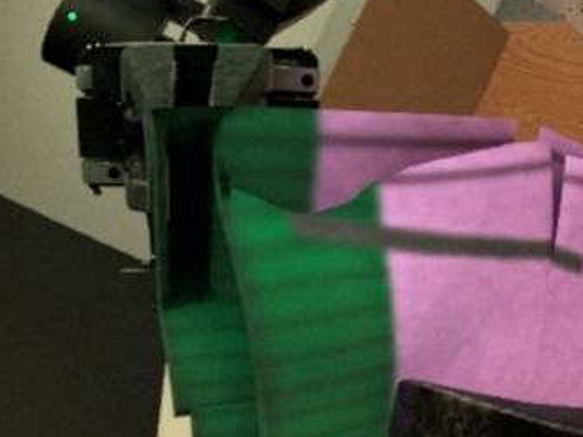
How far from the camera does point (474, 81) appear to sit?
984mm

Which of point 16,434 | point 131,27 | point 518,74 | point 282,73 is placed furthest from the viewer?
point 16,434

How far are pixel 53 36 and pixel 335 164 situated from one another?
208 millimetres

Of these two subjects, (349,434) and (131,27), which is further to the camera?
(131,27)

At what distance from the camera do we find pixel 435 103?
3.183ft

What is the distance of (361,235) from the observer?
10.3cm

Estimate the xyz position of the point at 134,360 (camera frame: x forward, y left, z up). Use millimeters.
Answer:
(1742, 608, -574)

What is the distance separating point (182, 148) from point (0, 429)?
1407mm

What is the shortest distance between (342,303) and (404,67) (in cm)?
90.3

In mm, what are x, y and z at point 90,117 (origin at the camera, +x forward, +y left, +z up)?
(173, 80, 41)

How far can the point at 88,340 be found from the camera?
1680 mm

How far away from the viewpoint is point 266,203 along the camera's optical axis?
4.10 inches

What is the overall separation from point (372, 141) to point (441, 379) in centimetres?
6.0

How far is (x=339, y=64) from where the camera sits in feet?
2.843

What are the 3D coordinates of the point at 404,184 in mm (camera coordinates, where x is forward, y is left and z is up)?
(102, -25, 7)

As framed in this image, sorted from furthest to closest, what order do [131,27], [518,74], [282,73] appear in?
[518,74] → [131,27] → [282,73]

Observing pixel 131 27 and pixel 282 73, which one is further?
pixel 131 27

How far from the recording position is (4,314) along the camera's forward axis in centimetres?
150.4

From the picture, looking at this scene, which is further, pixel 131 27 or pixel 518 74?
pixel 518 74

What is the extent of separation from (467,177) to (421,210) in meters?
0.014

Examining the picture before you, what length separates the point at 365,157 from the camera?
3.89 inches

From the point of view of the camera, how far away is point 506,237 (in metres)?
0.109
